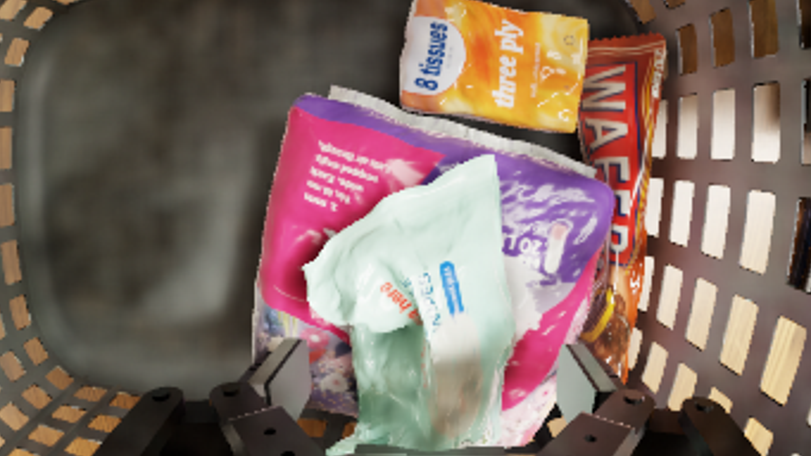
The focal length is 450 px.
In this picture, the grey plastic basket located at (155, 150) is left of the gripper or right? left
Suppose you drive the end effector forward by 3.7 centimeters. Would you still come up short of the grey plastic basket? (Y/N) Y
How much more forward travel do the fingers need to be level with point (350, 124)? 1.7 centimeters
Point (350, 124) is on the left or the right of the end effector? left
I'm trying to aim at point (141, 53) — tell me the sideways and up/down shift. left 16.2 centimeters; up 14.1 centimeters
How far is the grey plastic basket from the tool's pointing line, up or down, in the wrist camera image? up 8.4 centimeters
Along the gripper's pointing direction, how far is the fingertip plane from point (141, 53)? 7.2 centimeters
